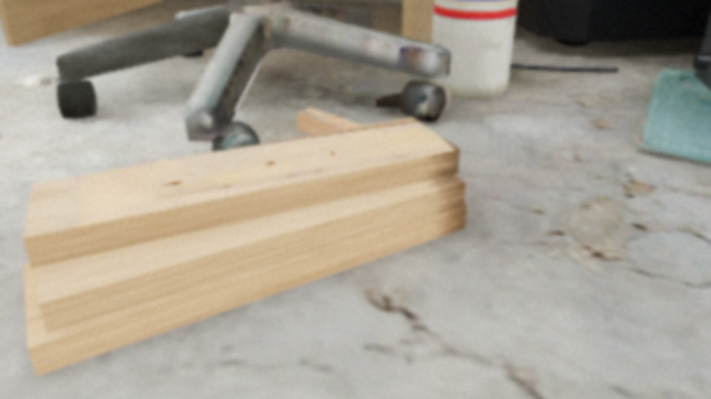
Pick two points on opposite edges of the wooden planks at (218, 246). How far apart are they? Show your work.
Actual size: about 35.1 cm
Opposite edges: (37, 301), (455, 176)
Apparent size = sqrt((455 - 37)^2 + (301 - 176)^2) = 436 px
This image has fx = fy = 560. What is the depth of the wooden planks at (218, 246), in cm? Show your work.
Distance = focal length * actual size / apparent size = 560 * 35.1 / 436 = 45.1 cm
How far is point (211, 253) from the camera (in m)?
0.418
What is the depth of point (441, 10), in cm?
84.3
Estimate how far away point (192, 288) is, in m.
0.420
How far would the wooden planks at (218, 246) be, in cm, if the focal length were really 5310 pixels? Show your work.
Distance = focal length * actual size / apparent size = 5310 * 35.1 / 436 = 427.5 cm
